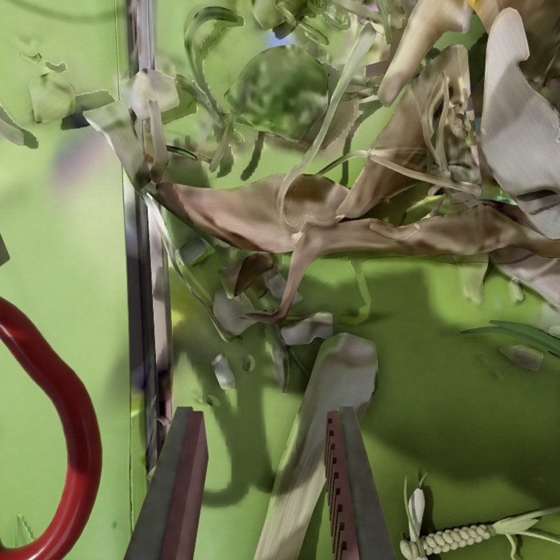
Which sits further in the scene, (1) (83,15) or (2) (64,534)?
(1) (83,15)

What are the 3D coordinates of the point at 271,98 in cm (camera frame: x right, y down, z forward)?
(-0.5, -10.4, 27.1)

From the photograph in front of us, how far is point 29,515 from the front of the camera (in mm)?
278

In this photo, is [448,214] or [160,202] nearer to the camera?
[448,214]

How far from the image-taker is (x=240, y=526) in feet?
0.913

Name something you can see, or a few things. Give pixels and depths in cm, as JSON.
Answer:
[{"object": "long brown husk", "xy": [475, 238], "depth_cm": 24.6}, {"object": "dry husk leaf", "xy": [523, 167], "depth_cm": 26.3}]

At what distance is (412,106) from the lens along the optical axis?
0.260 metres

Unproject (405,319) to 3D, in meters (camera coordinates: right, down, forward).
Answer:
(0.076, 0.024, 0.287)

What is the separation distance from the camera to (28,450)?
0.922ft

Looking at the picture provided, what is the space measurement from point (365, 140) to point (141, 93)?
0.142 meters

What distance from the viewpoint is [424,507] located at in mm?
268

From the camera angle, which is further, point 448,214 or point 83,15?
point 83,15

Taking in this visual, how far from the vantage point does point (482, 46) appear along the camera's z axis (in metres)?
0.301

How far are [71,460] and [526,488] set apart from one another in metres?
0.250

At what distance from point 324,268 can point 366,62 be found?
0.419 feet

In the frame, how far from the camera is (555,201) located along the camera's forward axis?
0.913 ft

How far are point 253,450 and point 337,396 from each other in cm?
6.1

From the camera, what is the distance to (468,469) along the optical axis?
27.9 cm
